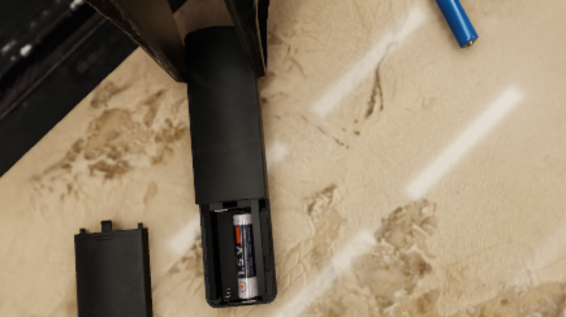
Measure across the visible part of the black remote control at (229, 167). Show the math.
Real size ≈ 15.2 cm
Endpoints: (217, 26), (241, 306)
Size in pixels = sqrt((241 - 217)^2 + (306 - 26)^2) = 281 px
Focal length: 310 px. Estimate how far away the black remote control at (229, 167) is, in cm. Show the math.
Depth = focal length * real size / size in pixels = 310 * 15.2 / 281 = 16.8 cm
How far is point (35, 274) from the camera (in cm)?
17.3
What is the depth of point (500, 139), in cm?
17.3
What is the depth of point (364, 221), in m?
0.172
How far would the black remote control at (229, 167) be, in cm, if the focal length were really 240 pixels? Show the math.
Depth = focal length * real size / size in pixels = 240 * 15.2 / 281 = 13.0 cm
